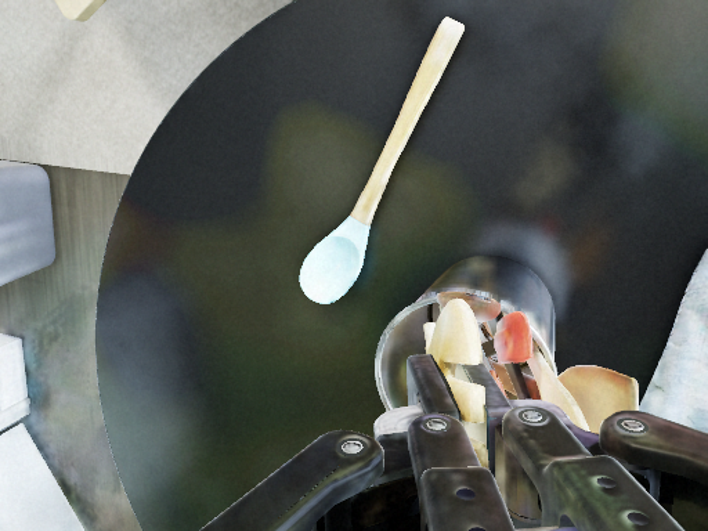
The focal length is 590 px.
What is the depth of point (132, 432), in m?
0.832
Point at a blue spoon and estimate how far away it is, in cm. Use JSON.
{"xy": [328, 274], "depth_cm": 64.0}
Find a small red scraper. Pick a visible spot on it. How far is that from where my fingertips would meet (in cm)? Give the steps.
Where the fingertips would meet: pixel (442, 386), depth ≈ 16.8 cm
Small red scraper: pixel (510, 350), depth ≈ 41.5 cm
Ahead = object depth - fingertip depth = 41.5 - 16.8 = 24.7 cm
Right of the fingertips ≈ 8.5 cm
Down from the fingertips ≈ 2.5 cm
Total distance = √(ahead² + right² + down²) = √(24.7² + 8.5² + 2.5²) = 26.2 cm
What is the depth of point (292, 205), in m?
0.655
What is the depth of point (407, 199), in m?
0.608
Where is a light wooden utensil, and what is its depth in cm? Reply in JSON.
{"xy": [448, 333], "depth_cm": 15.7}
